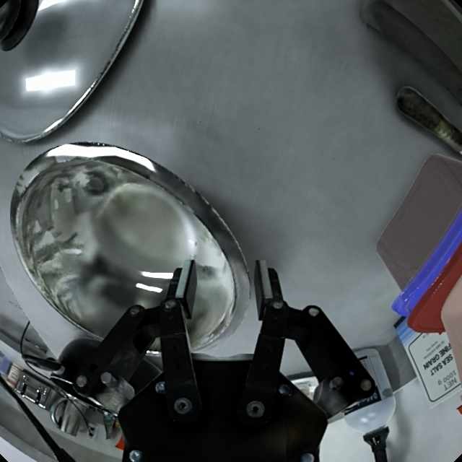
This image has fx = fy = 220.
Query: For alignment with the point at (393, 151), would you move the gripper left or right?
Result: Aligning the TCP with the point at (393, 151) requires a shift to the right.
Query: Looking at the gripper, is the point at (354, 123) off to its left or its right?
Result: To reach the point at (354, 123), the hand has to go right.
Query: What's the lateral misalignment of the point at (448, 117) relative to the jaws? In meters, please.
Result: The left-right offset of the point at (448, 117) with respect to the end effector is 0.224 meters right.
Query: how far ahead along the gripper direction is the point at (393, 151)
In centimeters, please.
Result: Counting only the direction the gripper points, the point at (393, 151) is ahead of the jaw tips by 4.7 centimeters.
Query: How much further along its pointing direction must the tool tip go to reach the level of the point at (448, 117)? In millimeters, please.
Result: The forward distance from the fingertips along the gripper's axis to the point at (448, 117) is 46 millimeters.
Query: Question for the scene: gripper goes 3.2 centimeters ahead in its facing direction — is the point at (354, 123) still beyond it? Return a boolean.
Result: true
